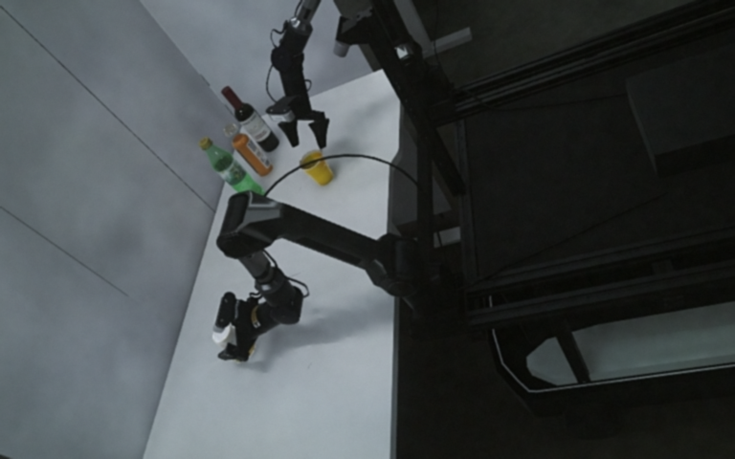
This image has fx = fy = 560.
Pixel (650, 373) is less than 0.9 m from camera, true?
(a) No (b) Yes

(a)

Looking at this photo, what's the depth of pixel (65, 331)?
(a) 1.85 m (b) 1.13 m

(b)

Not the pixel distance, the real one: how far is pixel (65, 331) from the green plastic soda bottle at (217, 157)?
(a) 1.00 m (b) 0.32 m (c) 0.56 m (d) 1.78 m

(c)

Compare the depth of the green plastic soda bottle at (217, 157) and pixel (16, 381). Which is farther?
(a) pixel (16, 381) (b) the green plastic soda bottle at (217, 157)

(b)

Tell me if the orange juice bottle at (250, 152) is farther away than pixel (475, 323).
(a) Yes (b) No

(a)

Guess how far the dark wine bottle at (257, 130) is from the lens.
(a) 0.52 m (b) 1.67 m (c) 0.29 m (d) 0.93 m

(b)

How far is it from the dark wine bottle at (257, 130) over to the orange juice bottle at (250, 152)?
(a) 0.10 m (b) 0.05 m

(a)

